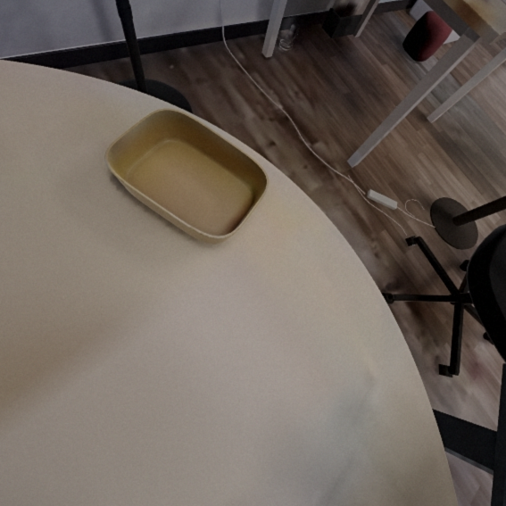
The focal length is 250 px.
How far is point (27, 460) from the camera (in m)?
0.200
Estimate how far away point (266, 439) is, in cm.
24.5
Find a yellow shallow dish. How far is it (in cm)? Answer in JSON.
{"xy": [166, 167], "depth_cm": 32.1}
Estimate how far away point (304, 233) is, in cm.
33.9
